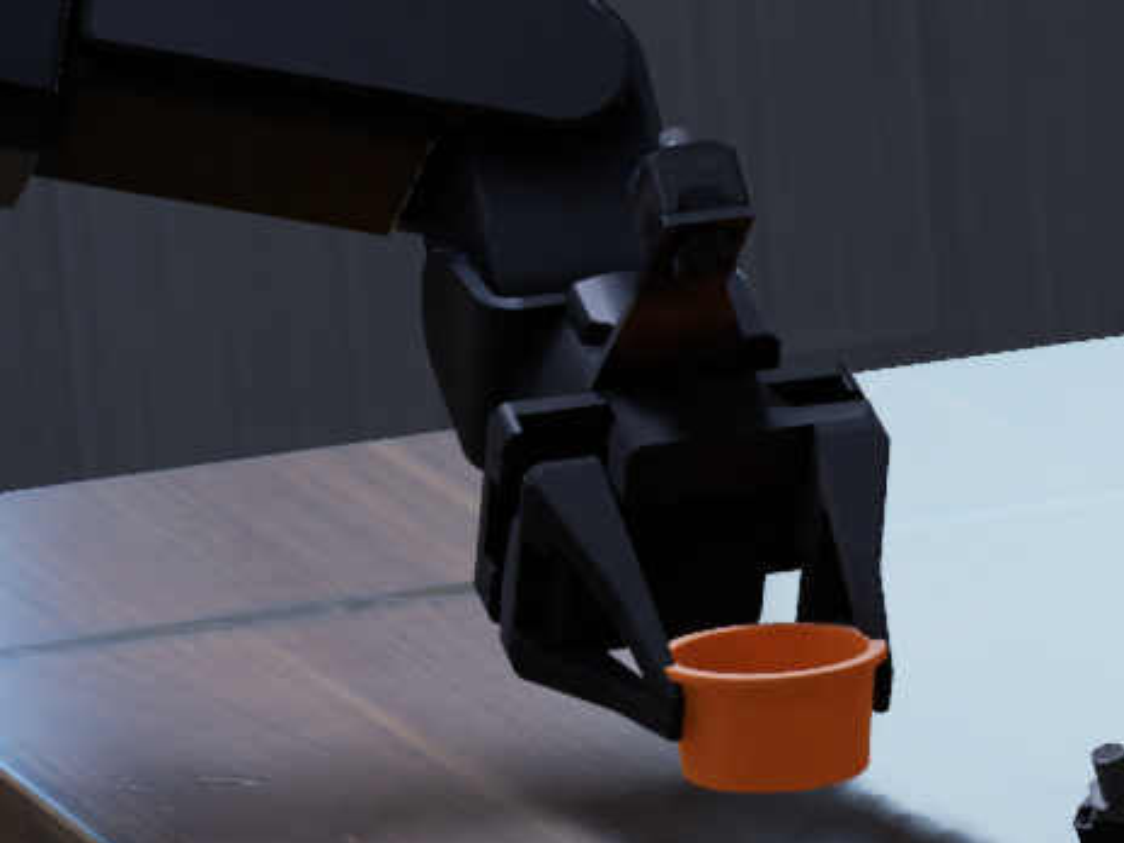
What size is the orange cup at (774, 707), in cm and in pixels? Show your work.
Real size ≈ 4.9 cm
Edge pixels: (686, 707), (871, 707)
Size in pixels = 871 − 686 = 185 px
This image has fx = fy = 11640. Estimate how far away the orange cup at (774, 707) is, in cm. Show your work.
Depth = focal length × real size / size in pixels = 11640 × 4.9 / 185 = 308.3 cm
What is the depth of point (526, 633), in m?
3.084
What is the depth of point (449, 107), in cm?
314.2
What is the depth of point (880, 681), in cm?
305.3
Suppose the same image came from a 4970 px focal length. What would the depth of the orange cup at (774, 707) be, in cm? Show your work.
Depth = focal length × real size / size in pixels = 4970 × 4.9 / 185 = 131.6 cm
